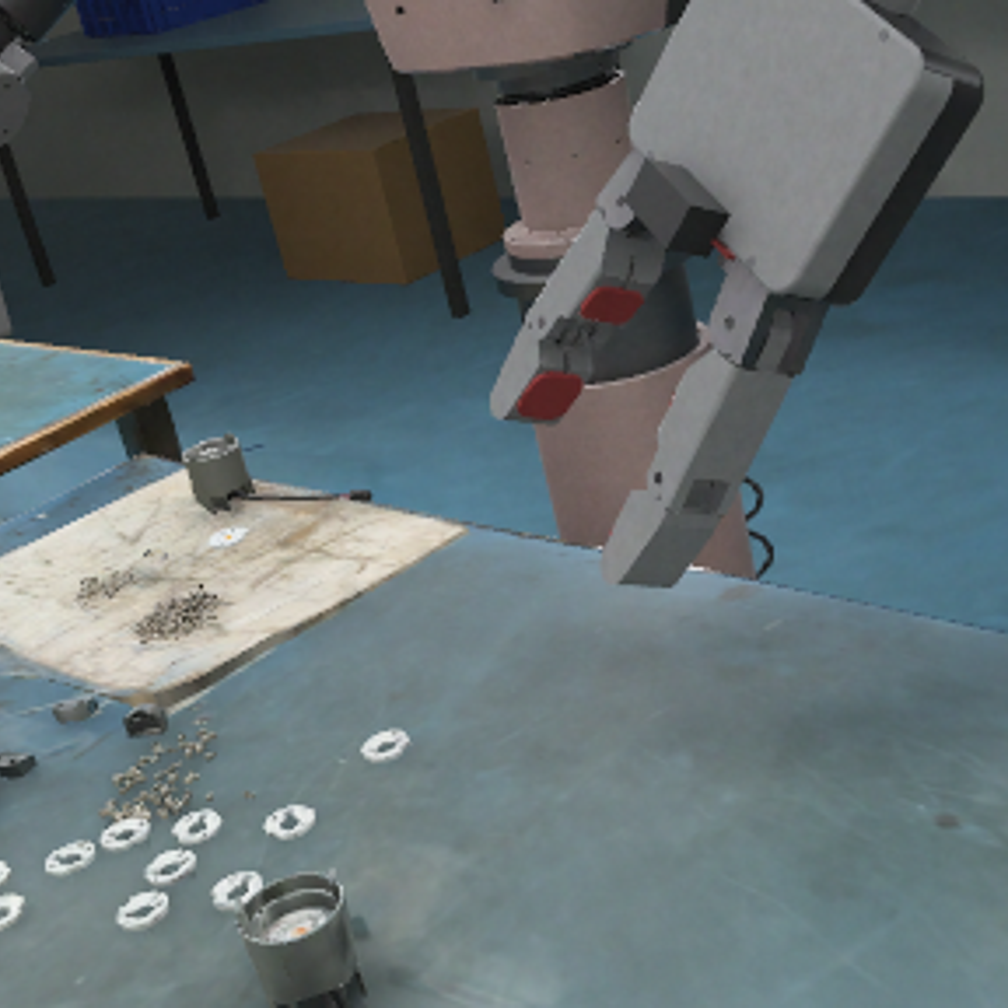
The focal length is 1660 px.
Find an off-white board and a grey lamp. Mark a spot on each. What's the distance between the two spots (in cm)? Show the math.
Off-white board: at (92, 652), depth ≈ 105.7 cm
Grey lamp: at (302, 922), depth ≈ 69.6 cm
Gap across the image ≈ 19.2 cm
Depth gap = 105.7 - 69.6 = 36.1 cm
Straight-line distance = √(gap across the image² + depth gap²) = √(19.2² + 36.1²) = 40.9 cm
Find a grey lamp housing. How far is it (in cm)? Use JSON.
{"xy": [218, 456], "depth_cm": 121.3}
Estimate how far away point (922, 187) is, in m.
0.67
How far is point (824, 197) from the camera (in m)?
0.67
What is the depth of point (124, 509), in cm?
128.1
